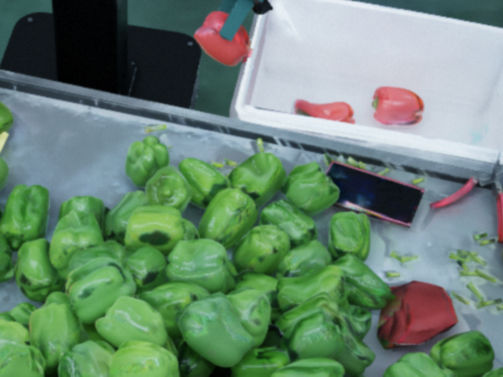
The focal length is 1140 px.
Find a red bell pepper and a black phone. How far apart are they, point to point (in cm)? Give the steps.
Red bell pepper: at (216, 49), depth ~ 184.2 cm
Black phone: at (368, 197), depth ~ 197.8 cm
Difference across the image ~ 36.2 cm
Depth difference = 197.8 - 184.2 = 13.6 cm
Distance = sqrt(difference across the image**2 + depth difference**2) = sqrt(36.2**2 + 13.6**2) = 38.7 cm
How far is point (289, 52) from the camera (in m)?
2.402
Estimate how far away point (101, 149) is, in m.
2.043
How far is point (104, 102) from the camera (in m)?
2.088
